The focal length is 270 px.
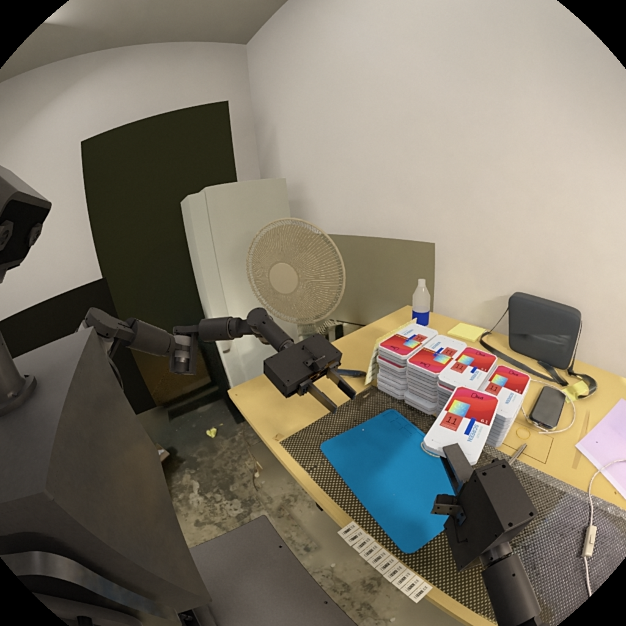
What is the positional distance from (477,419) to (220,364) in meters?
1.71

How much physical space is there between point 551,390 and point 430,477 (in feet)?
1.46

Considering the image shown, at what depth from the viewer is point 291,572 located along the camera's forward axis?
56.7 centimetres

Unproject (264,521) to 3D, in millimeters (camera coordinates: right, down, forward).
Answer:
(-170, 729, 751)

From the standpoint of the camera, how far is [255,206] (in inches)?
51.94

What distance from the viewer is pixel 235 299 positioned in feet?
4.61

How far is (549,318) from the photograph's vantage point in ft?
1.97

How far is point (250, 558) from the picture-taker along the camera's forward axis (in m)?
0.61

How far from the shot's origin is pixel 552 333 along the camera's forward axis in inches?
23.57

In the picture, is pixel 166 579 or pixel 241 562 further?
pixel 241 562

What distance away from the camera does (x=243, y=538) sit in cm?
68.6

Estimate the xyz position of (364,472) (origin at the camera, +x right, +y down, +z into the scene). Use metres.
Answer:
(0.101, 0.312, 0.465)

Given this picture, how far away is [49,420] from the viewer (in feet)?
0.39

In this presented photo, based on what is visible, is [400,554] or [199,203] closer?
[400,554]

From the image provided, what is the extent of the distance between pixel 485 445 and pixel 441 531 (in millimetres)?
225

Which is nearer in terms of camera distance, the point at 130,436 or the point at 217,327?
the point at 130,436

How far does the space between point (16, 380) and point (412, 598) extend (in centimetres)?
55.3
